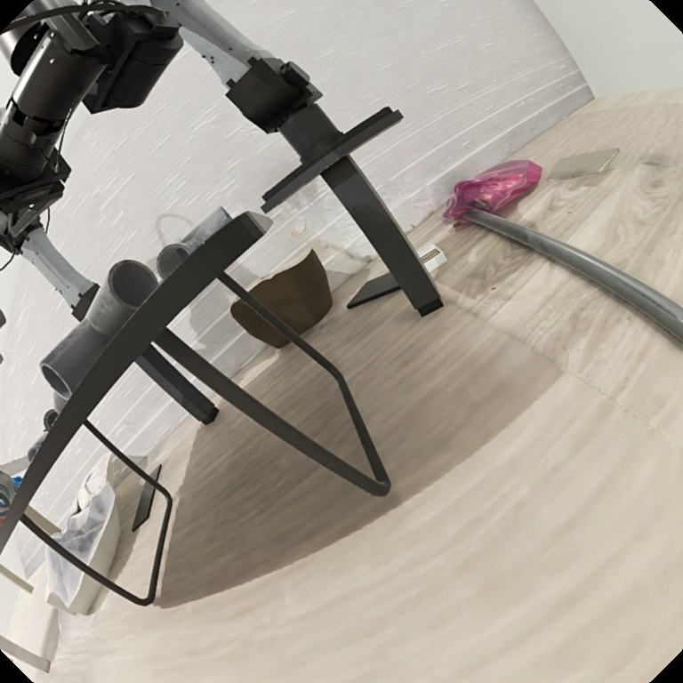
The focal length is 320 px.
Please identify which of the dark flat slab at x=144, y=510 and the point at x=375, y=217 is nearest the camera.
the point at x=375, y=217
Where along the depth axis is the pink plastic bag at x=486, y=196, counting from the camera? No need to be exact.
approximately 0.54 m
Which is more close to camera, the point at x=425, y=250 or the long grey pipe at x=594, y=268?
the long grey pipe at x=594, y=268
What is the depth value of the point at x=414, y=276? No need to be exact.
approximately 0.43 m
what is distance of the point at x=35, y=224 to the camera
No need to be exact.
approximately 0.40 m
